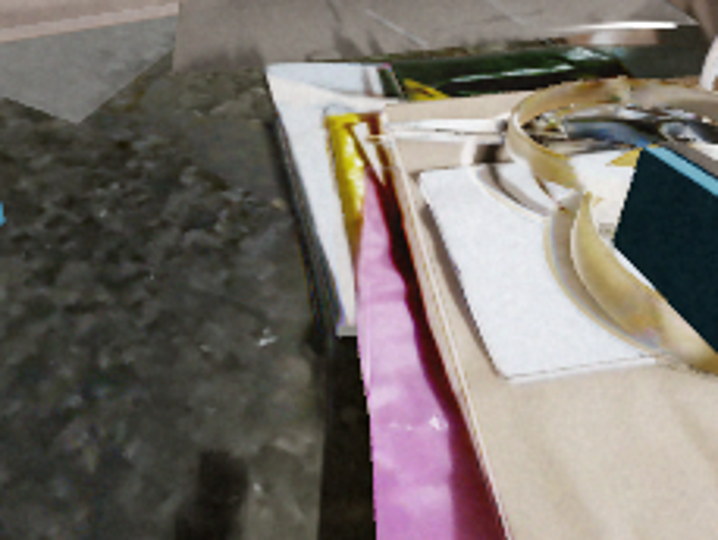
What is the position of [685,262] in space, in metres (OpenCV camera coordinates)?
(0.041, -0.001, 0.077)

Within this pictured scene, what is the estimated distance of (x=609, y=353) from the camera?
0.630ft

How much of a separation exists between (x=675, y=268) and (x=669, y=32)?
0.331 metres

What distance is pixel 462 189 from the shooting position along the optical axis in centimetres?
24.9

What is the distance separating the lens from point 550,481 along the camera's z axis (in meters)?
0.165

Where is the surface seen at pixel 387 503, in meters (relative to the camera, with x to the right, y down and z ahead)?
(0.008, 0.063, 0.164)

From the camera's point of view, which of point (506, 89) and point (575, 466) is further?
point (506, 89)

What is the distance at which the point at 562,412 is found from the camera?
18.0 cm

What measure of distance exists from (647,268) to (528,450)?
0.331 ft

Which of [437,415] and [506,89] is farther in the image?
[506,89]

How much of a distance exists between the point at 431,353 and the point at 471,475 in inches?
1.68

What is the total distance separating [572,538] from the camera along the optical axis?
0.509ft

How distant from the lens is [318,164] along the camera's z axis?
0.280m

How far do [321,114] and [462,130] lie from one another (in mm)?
75

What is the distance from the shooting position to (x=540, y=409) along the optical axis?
18.0 centimetres

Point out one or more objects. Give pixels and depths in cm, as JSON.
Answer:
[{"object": "tan tape ring", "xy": [609, 177], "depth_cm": 21.1}, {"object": "white paper sheet", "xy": [518, 309], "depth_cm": 20.5}]

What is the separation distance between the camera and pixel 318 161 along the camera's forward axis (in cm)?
28.1
